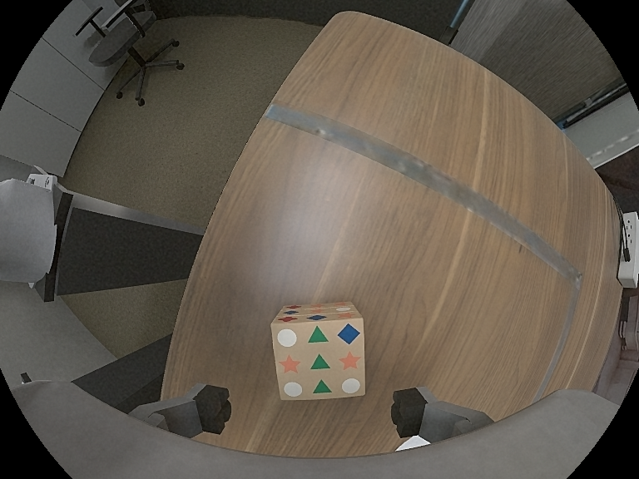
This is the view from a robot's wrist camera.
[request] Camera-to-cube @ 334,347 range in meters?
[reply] 0.132 m.
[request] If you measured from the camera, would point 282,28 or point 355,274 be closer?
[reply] Point 355,274.
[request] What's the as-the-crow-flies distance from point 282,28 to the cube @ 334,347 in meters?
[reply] 1.868 m.
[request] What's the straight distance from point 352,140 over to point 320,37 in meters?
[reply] 0.154 m.
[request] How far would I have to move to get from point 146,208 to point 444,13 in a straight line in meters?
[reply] 1.973 m.
